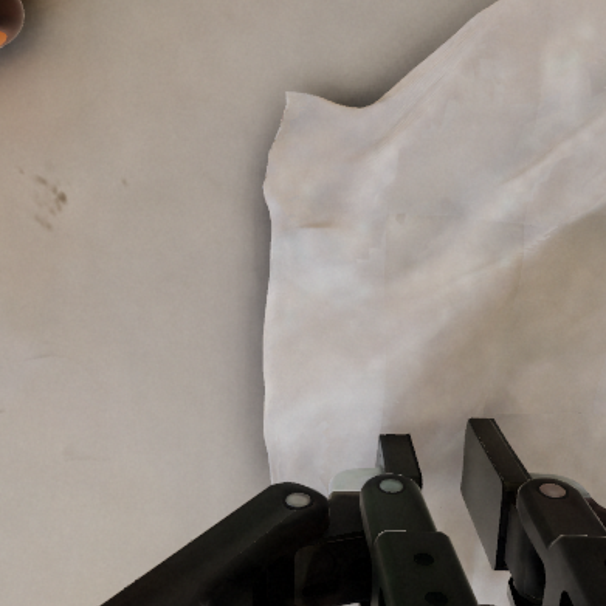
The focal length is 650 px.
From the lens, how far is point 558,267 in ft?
0.486

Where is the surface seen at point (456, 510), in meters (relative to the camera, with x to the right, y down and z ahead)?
(0.042, 0.056, 0.174)

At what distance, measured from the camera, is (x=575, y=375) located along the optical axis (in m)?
0.174

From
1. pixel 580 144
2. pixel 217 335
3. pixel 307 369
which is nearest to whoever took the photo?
pixel 580 144

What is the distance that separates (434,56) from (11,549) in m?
0.187

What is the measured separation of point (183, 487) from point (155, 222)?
8.0 centimetres

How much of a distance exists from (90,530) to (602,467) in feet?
0.499

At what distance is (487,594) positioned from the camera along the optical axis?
0.172 metres

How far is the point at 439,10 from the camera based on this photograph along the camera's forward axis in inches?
6.44

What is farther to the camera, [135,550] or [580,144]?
[135,550]

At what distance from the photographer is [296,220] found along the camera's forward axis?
6.29 inches

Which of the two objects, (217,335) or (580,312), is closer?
(580,312)

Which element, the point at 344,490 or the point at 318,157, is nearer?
the point at 344,490

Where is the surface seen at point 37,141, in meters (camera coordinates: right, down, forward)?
(-0.070, -0.042, 0.172)

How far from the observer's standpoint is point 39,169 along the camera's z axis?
0.570 ft

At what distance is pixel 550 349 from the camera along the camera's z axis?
16.6 centimetres

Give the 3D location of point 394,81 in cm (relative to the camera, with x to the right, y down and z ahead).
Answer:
(2.3, -5.6, 16.7)

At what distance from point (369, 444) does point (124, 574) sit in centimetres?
9.9

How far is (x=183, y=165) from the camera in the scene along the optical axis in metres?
0.173

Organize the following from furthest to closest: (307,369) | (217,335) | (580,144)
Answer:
(217,335)
(307,369)
(580,144)

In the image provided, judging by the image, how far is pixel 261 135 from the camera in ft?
0.561

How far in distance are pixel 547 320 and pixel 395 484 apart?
0.205 feet
